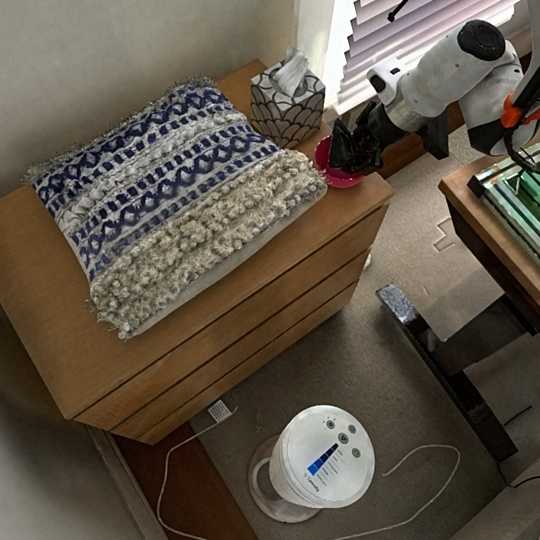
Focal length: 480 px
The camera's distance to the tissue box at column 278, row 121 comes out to 3.2 feet.
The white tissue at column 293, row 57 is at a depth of 3.1 feet.
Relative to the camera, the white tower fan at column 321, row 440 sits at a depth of 2.0 feet.
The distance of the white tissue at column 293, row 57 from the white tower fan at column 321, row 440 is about 2.4 feet.
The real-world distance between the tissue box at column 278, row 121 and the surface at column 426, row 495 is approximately 3.9 feet.
